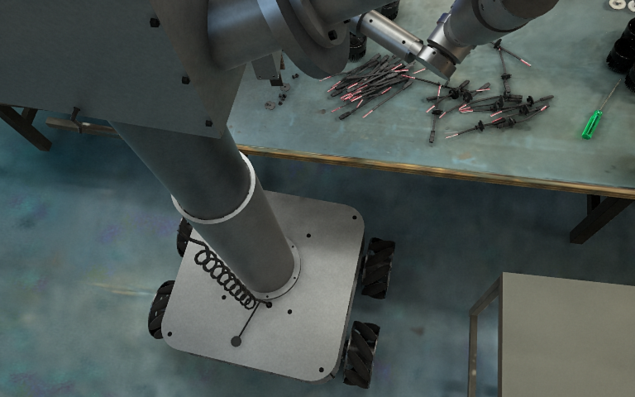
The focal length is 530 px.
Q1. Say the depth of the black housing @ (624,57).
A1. The black housing @ (624,57) sits about 1.110 m away.

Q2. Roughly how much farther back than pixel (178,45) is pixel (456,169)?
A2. Pixel (456,169) is 0.669 m farther back.

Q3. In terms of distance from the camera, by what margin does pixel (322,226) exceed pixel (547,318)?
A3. 0.306 m behind.

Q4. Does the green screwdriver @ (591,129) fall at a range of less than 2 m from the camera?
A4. Yep

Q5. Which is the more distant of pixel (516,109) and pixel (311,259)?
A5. Pixel (311,259) sits farther back.

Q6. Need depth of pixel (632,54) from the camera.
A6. Approximately 1.132 m.

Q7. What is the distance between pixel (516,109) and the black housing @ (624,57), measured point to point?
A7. They're about 0.242 m apart.

